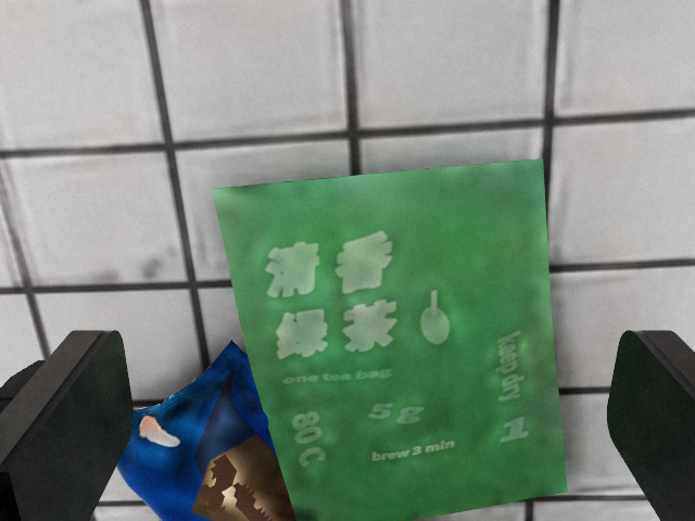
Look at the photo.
proximity winner the spot at pixel x=613, y=419 vs the green flat packet at x=453, y=280: the spot at pixel x=613, y=419
Euclidean the spot at pixel x=459, y=266–the spot at pixel x=691, y=274: 6 centimetres
the spot at pixel x=652, y=72 z-depth: 14 centimetres
camera-to-spot at pixel x=691, y=274 distance: 16 centimetres
the spot at pixel x=518, y=43 to the green flat packet at x=453, y=280 straight line: 6 centimetres
distance between the spot at pixel x=613, y=419 and the spot at pixel x=321, y=415: 8 centimetres
